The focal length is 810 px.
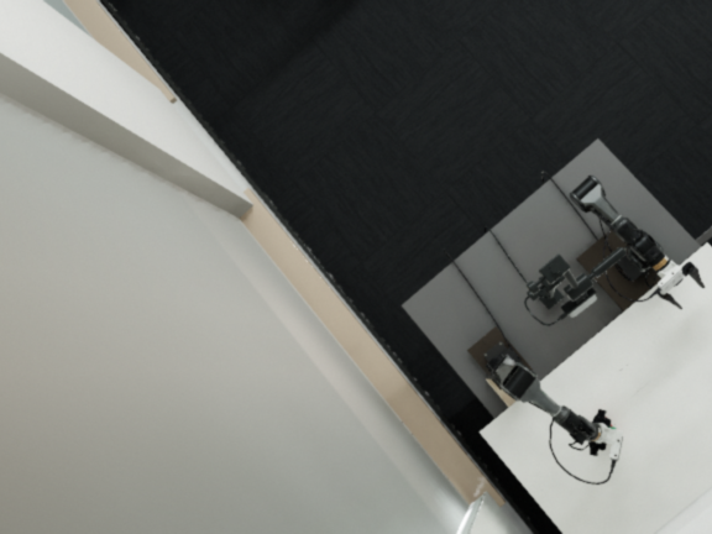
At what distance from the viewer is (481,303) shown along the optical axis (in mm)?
2865

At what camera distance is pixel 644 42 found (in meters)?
3.547

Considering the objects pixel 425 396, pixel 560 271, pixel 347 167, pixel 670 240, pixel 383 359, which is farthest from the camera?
pixel 347 167

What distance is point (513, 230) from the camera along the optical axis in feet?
9.426

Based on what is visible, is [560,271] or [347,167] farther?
[347,167]

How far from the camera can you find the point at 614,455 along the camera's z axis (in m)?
2.444

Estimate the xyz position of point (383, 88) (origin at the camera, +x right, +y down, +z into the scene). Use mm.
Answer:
(129, -829, 3776)

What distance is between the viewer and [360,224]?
371.7cm

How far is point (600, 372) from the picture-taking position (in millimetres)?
2711

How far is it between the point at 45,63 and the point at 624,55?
2.489 meters

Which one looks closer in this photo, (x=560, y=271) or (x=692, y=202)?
(x=560, y=271)

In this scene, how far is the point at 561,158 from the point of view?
3560 mm

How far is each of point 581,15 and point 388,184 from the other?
3.767ft

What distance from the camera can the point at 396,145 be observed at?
3729mm

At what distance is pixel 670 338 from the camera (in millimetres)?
2677

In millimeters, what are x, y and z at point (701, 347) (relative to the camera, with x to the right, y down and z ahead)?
(1140, 267, 2653)

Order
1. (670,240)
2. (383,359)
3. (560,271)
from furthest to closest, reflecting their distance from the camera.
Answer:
(383,359)
(670,240)
(560,271)

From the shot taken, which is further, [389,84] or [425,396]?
[389,84]

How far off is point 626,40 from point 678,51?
0.226 m

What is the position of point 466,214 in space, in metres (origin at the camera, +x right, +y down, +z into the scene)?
(0.494, -0.234, 3.619)

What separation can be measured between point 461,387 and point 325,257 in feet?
2.784

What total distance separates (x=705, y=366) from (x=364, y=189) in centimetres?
170.0

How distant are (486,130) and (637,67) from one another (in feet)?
2.321
